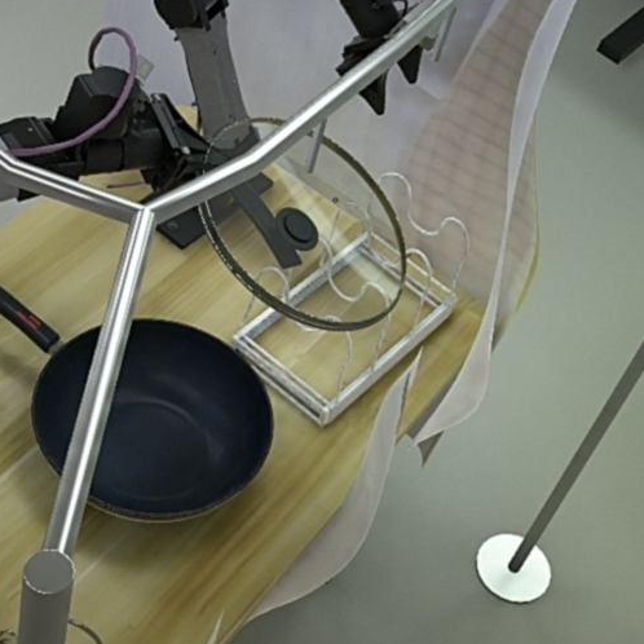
(1) Point (426, 591) or the white wire dish rack at (388, 360): which one is farther away from the camera? Tell me briefly.
Solution: Point (426, 591), I'd say.
(2) Depth reading at point (308, 388)? No need to be exact. Answer in a sentence.
Solution: I'd say 2.0 m.
(3) Identify whichever of point (159, 547) and point (601, 168) lies farther from the camera. Answer in a sentence.
Solution: Point (601, 168) is the more distant one.
